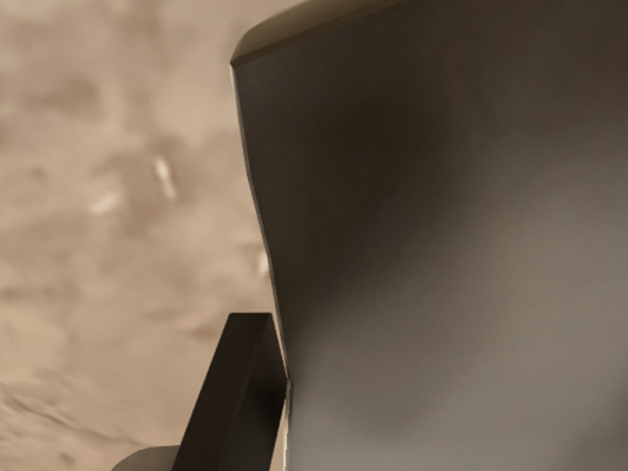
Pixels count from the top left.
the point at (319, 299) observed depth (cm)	9.1
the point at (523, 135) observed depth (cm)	6.9
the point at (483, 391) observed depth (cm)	9.8
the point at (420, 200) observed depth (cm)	7.7
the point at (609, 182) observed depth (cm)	7.1
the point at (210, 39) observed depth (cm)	21.1
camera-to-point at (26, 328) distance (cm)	31.3
